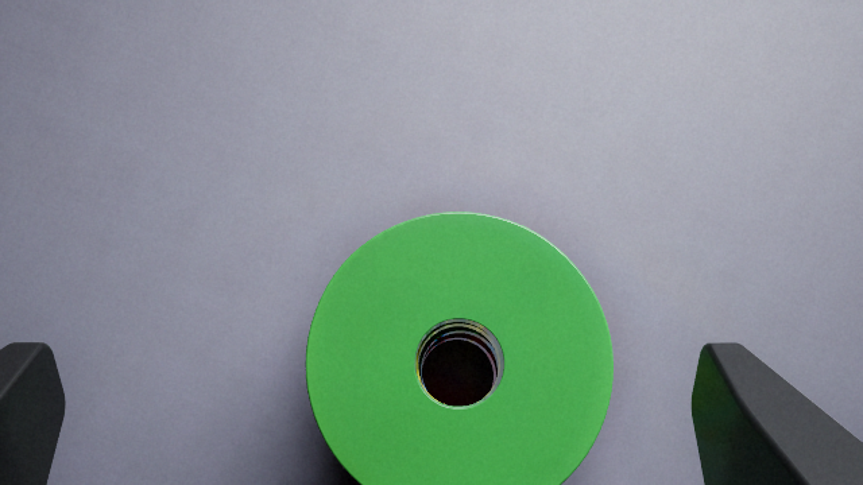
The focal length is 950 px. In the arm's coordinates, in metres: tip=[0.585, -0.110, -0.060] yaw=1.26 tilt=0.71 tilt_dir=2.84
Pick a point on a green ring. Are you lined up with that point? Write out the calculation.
Green ring: pixel (448, 253)
Where the gripper would land if lowered vertically: (388, 376)
Gap right in the image ≈ 0.009 m
Gap up in the image ≈ 0.019 m
Image right, in the arm's axes = (cos(yaw), sin(yaw)) = (cos(1.26), sin(1.26)) = (0.306, 0.952)
Image up, in the arm's axes = (-sin(yaw), cos(yaw)) = (-0.952, 0.306)
Move = gap right · image right + gap up · image up = 0.009 · (0.306, 0.952) + 0.019 · (-0.952, 0.306) = (-0.015, 0.014) m
Target = tip + move = (0.585, -0.110) + (-0.015, 0.014) = (0.570, -0.096) m
Distance to move = √((-0.015)² + 0.014²) = 0.021 m
Lined up (within 0.02 m)? 0.021 ≥ 0.02, so no
